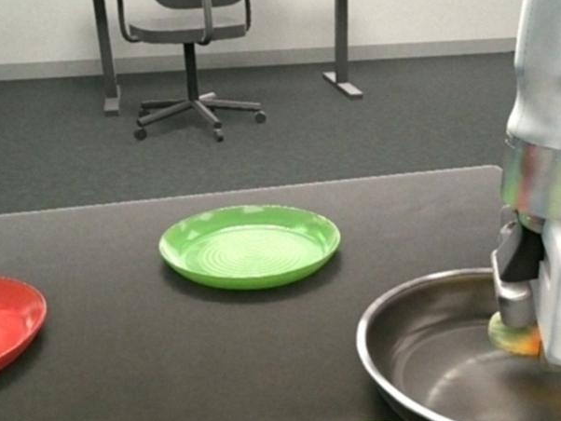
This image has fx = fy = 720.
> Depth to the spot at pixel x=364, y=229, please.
I'd estimate 81.7 centimeters.
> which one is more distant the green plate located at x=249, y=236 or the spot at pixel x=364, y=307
The green plate located at x=249, y=236, it's more distant.
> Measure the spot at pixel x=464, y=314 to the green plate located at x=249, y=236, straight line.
roughly 28.2 centimeters
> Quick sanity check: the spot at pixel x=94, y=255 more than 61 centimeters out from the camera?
Yep
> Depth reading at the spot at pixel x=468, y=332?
Its depth is about 59.0 centimeters.
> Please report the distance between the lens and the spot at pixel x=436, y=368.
I'd say 54.3 centimeters.
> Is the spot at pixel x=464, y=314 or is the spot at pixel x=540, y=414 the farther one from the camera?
The spot at pixel x=464, y=314 is deeper.
